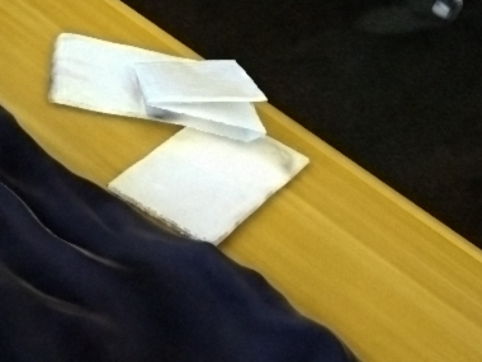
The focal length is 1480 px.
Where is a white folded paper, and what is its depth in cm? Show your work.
Pixel: (214, 111)
Edge pixels: (143, 100), (259, 100)
Size in the image = 259 − 143 = 116 px
Physical size ≈ 11.2 cm
Depth = focal length × physical size / size in the image = 1480 × 11.2 / 116 = 142.9 cm
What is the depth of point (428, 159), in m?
2.839
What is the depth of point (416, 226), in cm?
141.9
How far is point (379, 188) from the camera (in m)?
1.455
